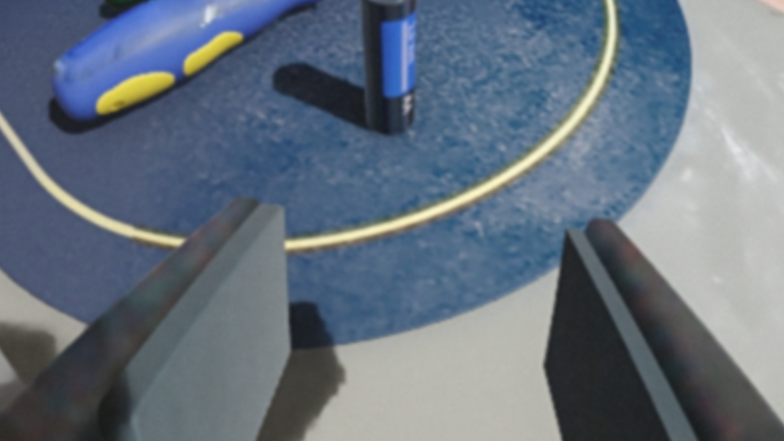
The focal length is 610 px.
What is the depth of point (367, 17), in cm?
13.9
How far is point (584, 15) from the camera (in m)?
0.204
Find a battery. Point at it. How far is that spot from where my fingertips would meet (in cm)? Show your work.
Where the fingertips would meet: pixel (419, 290), depth ≈ 7.8 cm
Battery: pixel (396, 39), depth ≈ 14.3 cm
Ahead = object depth - fingertip depth = 14.3 - 7.8 = 6.5 cm
Right of the fingertips ≈ -0.5 cm
Down from the fingertips ≈ -6.0 cm
Straight-line distance = √(ahead² + right² + down²) = √(6.5² + (-0.5)² + (-6.0)²) = 8.9 cm
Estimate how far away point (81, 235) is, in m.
0.162
